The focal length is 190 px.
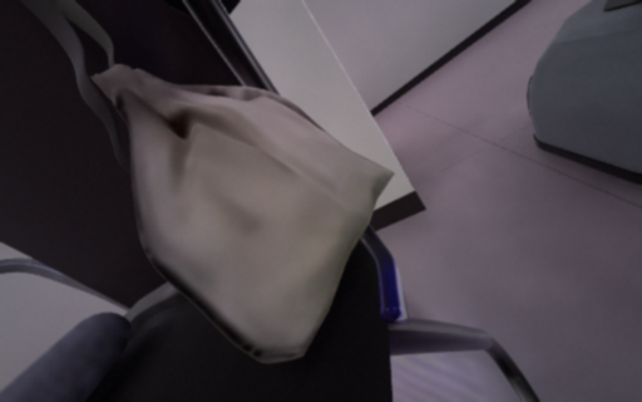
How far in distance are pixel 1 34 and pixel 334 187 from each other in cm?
25.0

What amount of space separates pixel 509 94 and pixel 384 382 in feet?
4.259

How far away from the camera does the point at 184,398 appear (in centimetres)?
7.7

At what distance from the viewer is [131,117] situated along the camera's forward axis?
0.260 ft

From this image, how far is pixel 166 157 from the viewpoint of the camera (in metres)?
0.070

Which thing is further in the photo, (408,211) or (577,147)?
(408,211)

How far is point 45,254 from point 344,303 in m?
0.463

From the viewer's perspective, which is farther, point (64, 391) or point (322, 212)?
point (64, 391)

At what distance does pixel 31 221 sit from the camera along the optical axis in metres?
0.239

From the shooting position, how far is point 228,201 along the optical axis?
0.212 feet

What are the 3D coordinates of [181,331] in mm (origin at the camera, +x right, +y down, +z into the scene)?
(-98, 91, 131)

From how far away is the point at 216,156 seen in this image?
2.86 inches

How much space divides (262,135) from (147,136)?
0.044 metres

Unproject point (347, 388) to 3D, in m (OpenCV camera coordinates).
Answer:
(0.011, 0.074, 0.074)

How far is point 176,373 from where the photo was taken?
0.311ft

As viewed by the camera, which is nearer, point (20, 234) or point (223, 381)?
point (223, 381)

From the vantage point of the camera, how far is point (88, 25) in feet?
0.361
